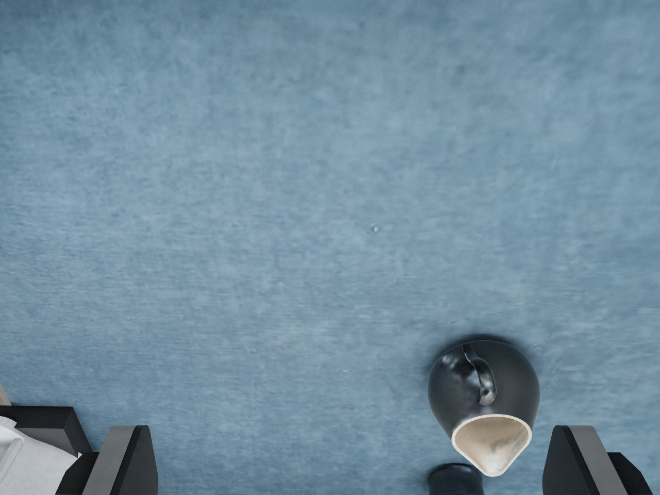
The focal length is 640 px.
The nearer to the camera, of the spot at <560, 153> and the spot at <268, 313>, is the spot at <560, 153>.
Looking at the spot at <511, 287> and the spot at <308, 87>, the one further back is the spot at <511, 287>.
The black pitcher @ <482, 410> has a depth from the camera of 47.5 centimeters.
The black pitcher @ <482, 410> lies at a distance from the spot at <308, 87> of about 26.8 centimeters.
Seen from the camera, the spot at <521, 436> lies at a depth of 51.1 centimeters.
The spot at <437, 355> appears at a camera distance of 53.7 centimeters.
